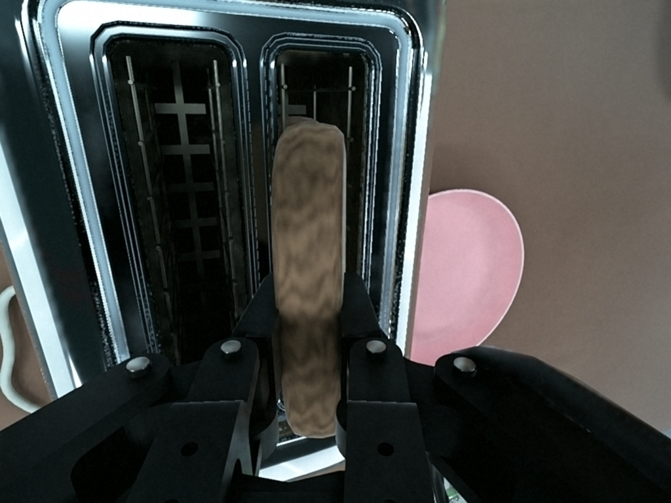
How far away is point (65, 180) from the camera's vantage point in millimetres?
104

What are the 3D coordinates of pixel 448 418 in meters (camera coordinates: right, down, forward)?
(0.024, 0.035, 0.080)

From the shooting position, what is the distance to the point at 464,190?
1.126ft

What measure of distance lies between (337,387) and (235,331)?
1.52 inches

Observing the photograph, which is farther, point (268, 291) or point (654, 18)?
point (654, 18)

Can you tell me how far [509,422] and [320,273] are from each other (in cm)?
5.3

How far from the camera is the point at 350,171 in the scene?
0.152 meters

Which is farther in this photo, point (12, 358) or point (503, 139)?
point (503, 139)

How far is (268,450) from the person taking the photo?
9.2 centimetres

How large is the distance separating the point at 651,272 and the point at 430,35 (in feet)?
1.967

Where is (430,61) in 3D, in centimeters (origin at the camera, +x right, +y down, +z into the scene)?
(3.2, -6.4, 13.0)

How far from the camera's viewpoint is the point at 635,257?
51.8 cm

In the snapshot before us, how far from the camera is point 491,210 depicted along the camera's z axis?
0.381 m

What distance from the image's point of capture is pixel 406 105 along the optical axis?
0.432ft

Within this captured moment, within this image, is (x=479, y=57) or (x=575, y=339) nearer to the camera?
(x=479, y=57)

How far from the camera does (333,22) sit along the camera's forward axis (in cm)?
11.9

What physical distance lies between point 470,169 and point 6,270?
390 mm
